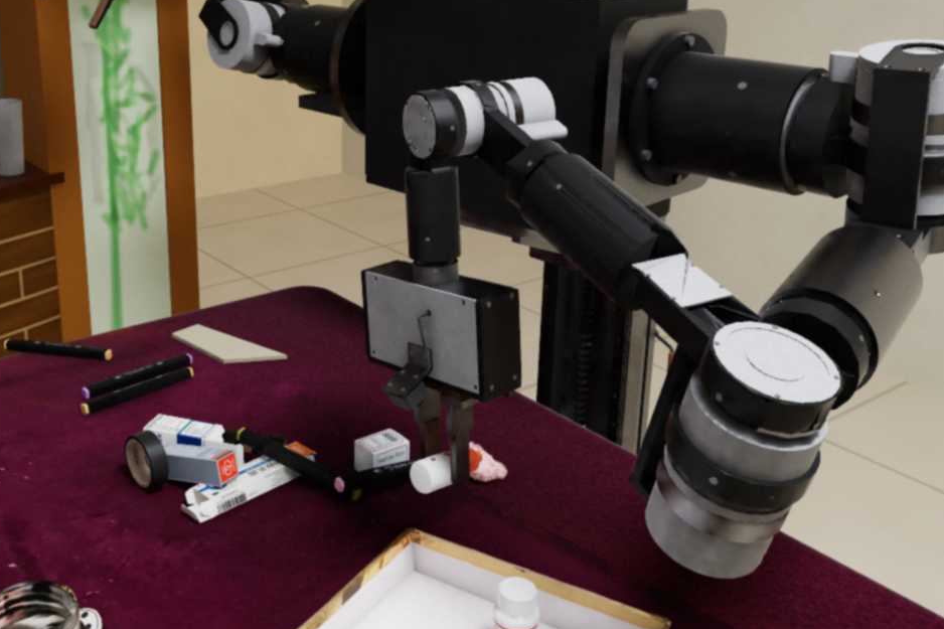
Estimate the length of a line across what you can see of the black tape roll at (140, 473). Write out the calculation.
Real size ≈ 5.8 cm
Edge pixels: (137, 432), (155, 488)
Size in pixels = √((155 − 137)² + (488 − 432)²) = 59 px
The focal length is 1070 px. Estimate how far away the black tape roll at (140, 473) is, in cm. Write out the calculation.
Distance = focal length × real size / size in pixels = 1070 × 5.8 / 59 = 105.2 cm
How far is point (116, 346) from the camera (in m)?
1.402
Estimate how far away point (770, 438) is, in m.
0.615
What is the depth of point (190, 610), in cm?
90.0
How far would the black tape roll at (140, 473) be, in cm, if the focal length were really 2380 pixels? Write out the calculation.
Distance = focal length × real size / size in pixels = 2380 × 5.8 / 59 = 234.0 cm
